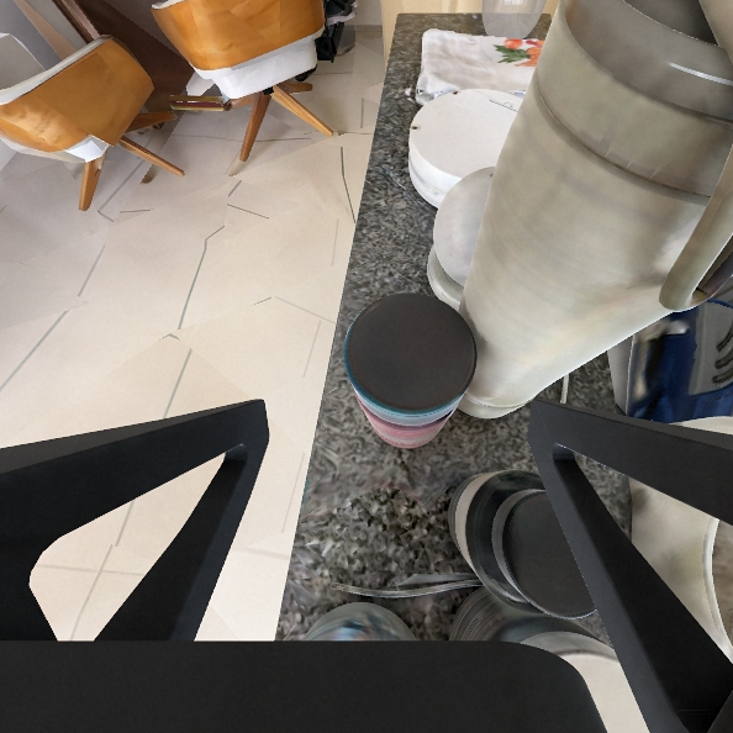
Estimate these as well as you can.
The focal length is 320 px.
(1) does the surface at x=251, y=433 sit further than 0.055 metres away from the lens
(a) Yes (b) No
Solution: (a) Yes
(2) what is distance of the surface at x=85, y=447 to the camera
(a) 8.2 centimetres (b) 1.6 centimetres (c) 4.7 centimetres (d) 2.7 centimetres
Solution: (c) 4.7 centimetres
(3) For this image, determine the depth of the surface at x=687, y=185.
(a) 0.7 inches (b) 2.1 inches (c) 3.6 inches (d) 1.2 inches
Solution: (b) 2.1 inches
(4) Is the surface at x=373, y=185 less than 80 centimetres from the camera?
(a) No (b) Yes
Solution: (b) Yes
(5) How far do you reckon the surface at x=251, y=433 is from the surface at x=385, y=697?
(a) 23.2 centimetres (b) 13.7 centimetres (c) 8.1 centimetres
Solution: (c) 8.1 centimetres
